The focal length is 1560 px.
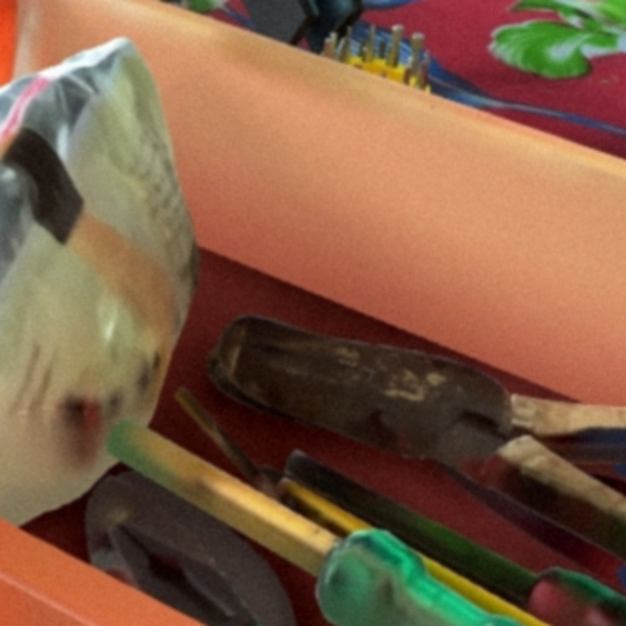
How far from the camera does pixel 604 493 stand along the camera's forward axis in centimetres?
35.1

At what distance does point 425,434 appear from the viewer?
1.205ft

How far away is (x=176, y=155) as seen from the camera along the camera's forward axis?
1.472 feet

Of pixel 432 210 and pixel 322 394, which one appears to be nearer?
pixel 322 394

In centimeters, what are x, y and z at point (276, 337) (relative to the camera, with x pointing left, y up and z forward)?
(0.9, -0.6, 39.3)

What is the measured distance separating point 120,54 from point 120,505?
0.13m

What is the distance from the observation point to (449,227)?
1.366ft

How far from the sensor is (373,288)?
433 millimetres

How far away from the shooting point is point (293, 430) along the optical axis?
38.9 centimetres

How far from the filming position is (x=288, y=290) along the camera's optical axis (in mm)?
442

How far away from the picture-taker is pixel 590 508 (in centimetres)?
34.8

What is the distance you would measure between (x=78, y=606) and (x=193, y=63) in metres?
0.22

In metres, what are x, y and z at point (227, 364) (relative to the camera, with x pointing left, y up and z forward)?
(0.021, -0.013, 0.385)

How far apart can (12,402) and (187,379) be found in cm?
7.4

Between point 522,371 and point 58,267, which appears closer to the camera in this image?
point 58,267

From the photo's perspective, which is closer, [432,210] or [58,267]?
[58,267]

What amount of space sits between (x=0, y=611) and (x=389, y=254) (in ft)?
0.60
